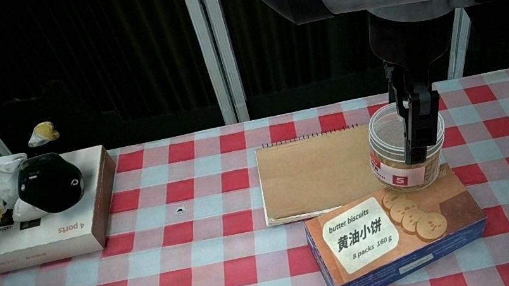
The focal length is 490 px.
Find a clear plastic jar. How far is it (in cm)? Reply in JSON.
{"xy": [418, 177], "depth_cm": 54.4}
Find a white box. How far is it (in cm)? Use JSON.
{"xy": [104, 195], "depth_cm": 71.2}
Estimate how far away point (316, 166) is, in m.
0.713
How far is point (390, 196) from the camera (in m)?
0.613
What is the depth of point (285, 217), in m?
0.657
